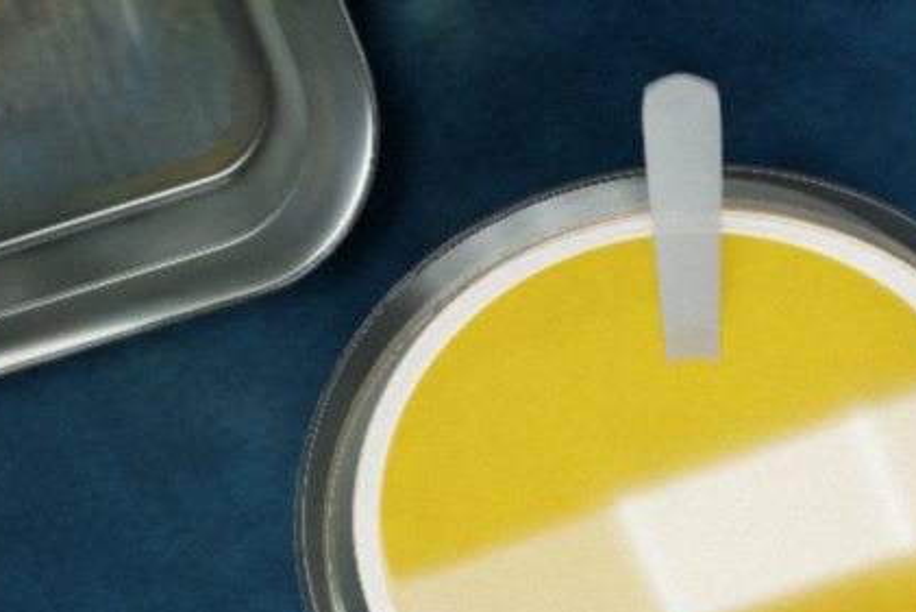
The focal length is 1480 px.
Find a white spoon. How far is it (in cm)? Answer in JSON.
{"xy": [699, 179], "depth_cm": 20.6}
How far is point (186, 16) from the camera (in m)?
0.255
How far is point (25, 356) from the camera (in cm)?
26.7
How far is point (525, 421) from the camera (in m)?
0.238
